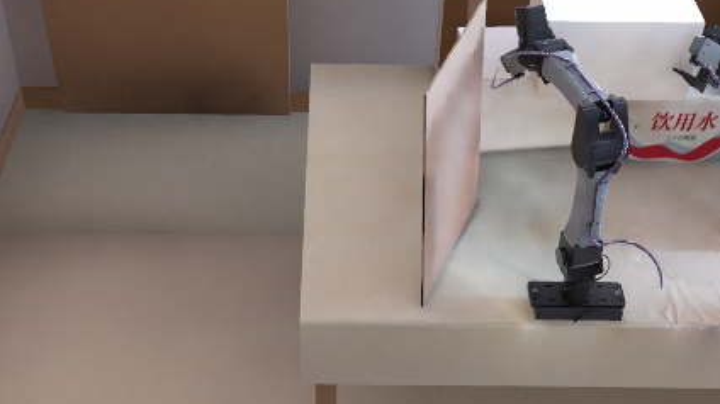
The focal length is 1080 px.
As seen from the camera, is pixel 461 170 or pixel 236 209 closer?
pixel 461 170

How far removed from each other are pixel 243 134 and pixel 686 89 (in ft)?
6.154

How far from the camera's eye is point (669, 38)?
2.408 m

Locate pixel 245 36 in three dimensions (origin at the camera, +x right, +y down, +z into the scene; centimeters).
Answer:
(-40.5, -58.5, 382.4)

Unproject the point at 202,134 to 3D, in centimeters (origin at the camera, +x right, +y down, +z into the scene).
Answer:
(-57.4, -24.5, 395.4)

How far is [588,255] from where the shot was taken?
86.58 inches

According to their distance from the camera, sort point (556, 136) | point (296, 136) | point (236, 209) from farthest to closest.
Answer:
point (296, 136)
point (236, 209)
point (556, 136)

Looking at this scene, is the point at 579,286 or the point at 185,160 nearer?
the point at 579,286

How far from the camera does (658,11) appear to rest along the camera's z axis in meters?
2.416

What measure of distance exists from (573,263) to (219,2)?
1.962 m

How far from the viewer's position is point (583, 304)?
2.259 meters

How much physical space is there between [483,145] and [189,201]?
1325 mm

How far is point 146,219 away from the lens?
3.598 m

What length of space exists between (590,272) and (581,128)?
35.5 centimetres

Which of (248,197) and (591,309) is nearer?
(591,309)

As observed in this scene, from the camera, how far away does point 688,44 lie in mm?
2420

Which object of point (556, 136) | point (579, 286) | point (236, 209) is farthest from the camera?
point (236, 209)

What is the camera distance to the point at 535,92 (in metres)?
2.516

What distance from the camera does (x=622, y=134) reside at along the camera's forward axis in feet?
6.672

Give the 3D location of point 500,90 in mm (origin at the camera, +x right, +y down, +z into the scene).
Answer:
(336, -267, 2602)

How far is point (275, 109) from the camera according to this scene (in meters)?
4.033

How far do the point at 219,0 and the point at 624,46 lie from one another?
1727mm

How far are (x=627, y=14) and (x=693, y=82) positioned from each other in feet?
0.682
